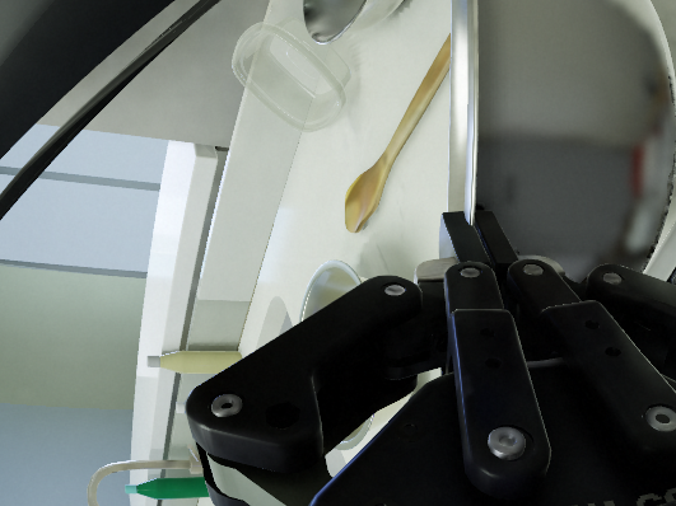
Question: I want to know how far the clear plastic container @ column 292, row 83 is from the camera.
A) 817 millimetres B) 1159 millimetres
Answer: A

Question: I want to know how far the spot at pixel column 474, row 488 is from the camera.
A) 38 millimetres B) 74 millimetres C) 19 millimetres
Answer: B

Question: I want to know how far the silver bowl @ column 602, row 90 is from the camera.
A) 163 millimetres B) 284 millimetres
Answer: A

